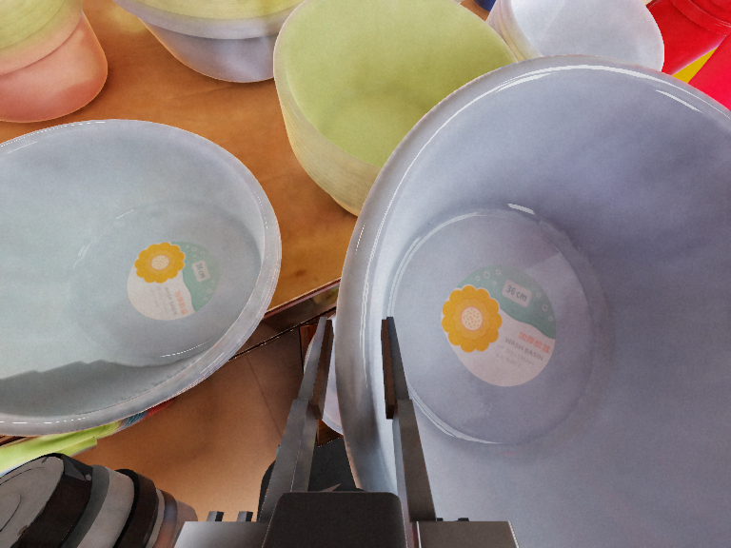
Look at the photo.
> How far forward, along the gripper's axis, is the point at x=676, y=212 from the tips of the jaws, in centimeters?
11 centimeters more.
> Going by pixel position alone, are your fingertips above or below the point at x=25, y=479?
The fingertips appear above the point at x=25, y=479 in the photo.
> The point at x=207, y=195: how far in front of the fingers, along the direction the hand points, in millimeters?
That'd be 300 millimeters.
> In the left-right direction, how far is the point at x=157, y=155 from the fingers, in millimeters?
Should be 298 millimeters left.
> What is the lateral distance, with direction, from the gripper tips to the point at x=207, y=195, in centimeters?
Roughly 27 centimeters left.
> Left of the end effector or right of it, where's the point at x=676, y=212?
Right, no doubt.
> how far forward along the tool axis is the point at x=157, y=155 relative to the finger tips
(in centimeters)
28 centimeters along the approach axis.
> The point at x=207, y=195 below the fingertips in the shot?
No.
